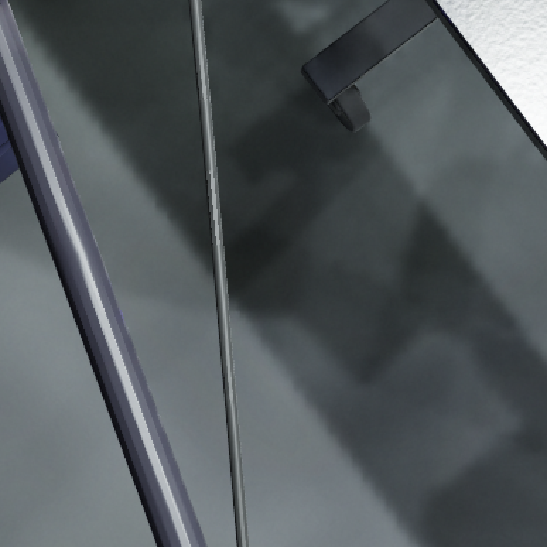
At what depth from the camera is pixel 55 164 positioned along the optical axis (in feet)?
3.149

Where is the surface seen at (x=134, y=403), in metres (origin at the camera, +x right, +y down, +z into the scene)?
(-0.066, 0.062, 0.950)

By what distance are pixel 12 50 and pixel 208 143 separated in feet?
0.347

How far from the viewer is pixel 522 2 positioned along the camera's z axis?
1.378 metres

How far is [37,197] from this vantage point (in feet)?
3.147

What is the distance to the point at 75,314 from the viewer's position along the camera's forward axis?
3.143ft

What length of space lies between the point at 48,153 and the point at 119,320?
8.8cm

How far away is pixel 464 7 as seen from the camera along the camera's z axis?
4.514 ft

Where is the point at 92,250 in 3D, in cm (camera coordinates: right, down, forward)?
(-8.7, -1.1, 95.9)

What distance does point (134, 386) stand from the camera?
951 mm

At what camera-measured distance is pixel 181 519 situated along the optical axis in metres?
0.946

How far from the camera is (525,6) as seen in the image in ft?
4.520

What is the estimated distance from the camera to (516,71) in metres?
1.374

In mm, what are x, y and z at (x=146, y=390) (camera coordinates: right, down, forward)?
(-61, 57, 955)

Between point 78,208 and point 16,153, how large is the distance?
0.134ft
